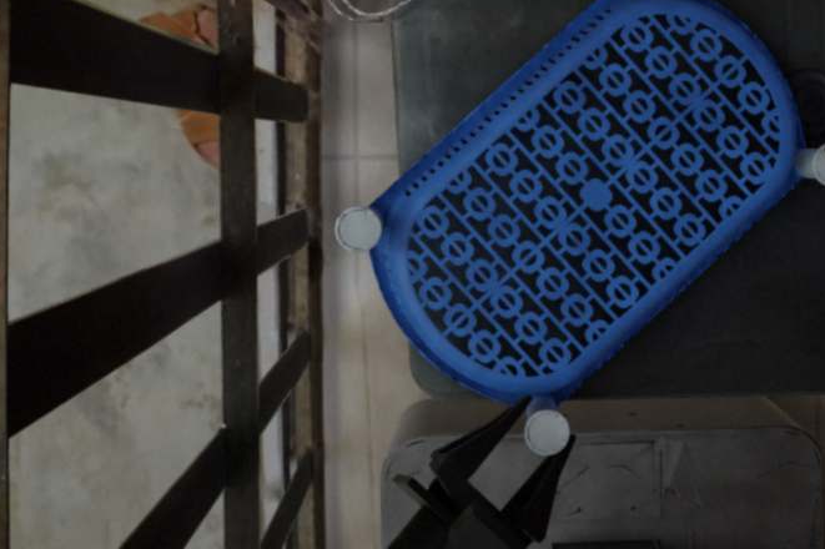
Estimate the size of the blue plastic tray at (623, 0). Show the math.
Physical size ≈ 32.5 cm
Edges: (416, 349), (757, 36)
Size in the image = √((757 - 416)² + (349 - 36)²) = 463 px
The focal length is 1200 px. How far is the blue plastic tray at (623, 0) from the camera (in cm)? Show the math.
Depth = focal length · physical size / size in the image = 1200 · 32.5 / 463 = 84.2 cm
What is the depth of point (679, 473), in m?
1.345
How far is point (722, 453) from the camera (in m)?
1.350
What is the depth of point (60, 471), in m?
1.626
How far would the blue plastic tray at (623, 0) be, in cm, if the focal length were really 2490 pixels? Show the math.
Depth = focal length · physical size / size in the image = 2490 · 32.5 / 463 = 174.8 cm
